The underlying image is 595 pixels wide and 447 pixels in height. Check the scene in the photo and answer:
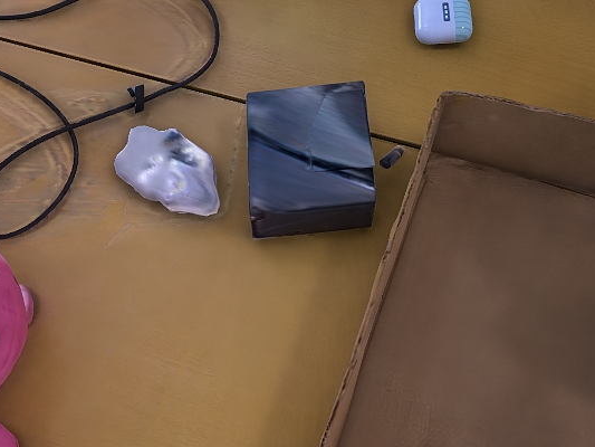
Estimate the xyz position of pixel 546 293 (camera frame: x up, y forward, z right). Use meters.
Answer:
(-0.051, 0.621, 0.181)

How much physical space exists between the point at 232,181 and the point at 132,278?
0.11 m

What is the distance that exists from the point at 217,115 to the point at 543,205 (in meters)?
0.27

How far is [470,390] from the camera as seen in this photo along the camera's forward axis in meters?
0.60

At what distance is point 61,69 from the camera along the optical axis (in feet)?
2.39

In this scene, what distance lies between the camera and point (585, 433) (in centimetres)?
58.0

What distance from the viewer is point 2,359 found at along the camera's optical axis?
0.56m

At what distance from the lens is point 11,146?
699 mm

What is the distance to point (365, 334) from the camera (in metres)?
0.54

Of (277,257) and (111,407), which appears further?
(277,257)

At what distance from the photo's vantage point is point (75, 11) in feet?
2.47

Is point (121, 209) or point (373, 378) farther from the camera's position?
point (121, 209)

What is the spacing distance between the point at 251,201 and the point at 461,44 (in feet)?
0.80

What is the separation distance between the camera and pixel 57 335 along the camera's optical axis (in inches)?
24.81

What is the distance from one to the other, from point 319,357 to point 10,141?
0.32 m

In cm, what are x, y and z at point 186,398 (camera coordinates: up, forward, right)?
(-12.5, 60.7, -7.9)

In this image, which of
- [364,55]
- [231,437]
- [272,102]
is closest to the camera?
[231,437]
